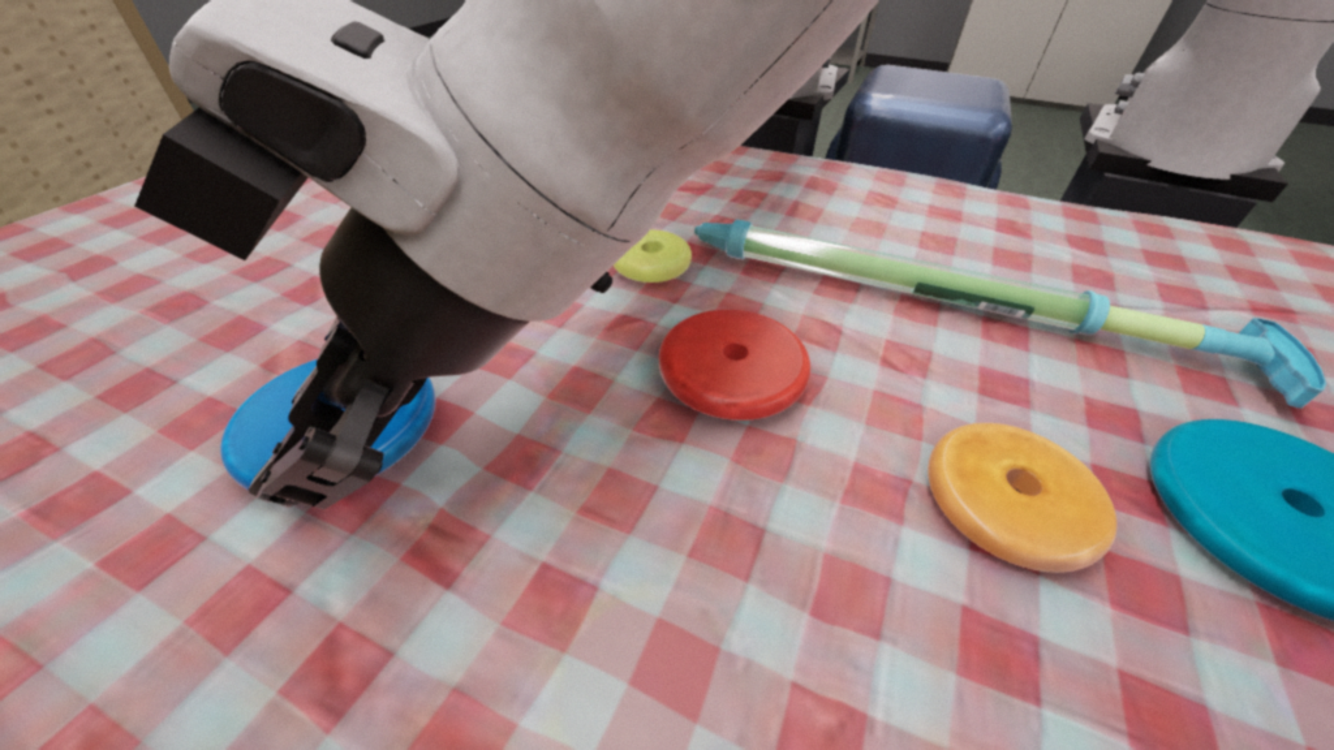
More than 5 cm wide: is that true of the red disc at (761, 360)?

yes

